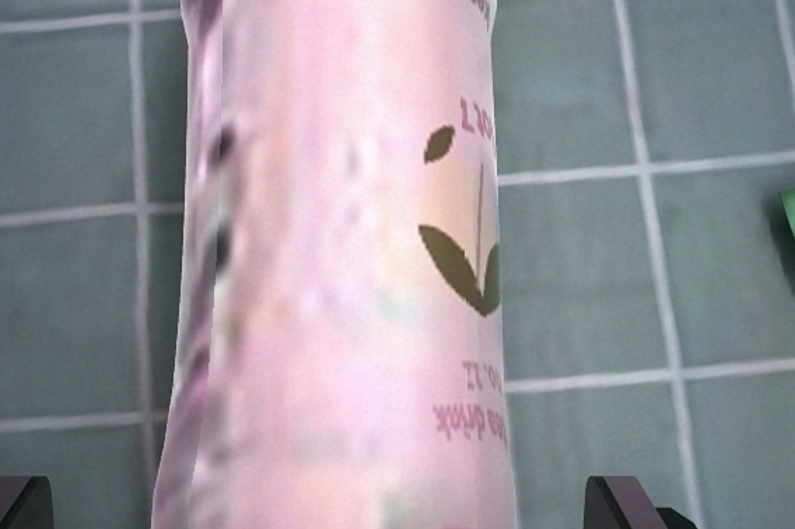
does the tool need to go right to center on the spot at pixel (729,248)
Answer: Yes
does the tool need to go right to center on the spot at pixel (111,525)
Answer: No
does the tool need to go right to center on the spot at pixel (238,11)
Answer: No
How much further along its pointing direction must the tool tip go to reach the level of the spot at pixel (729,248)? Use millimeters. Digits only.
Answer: 73
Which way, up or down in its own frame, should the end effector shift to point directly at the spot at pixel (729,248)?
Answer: up
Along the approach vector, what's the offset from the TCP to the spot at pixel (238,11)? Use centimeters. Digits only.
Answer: 3.4
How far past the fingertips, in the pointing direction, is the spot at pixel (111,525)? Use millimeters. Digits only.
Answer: 46
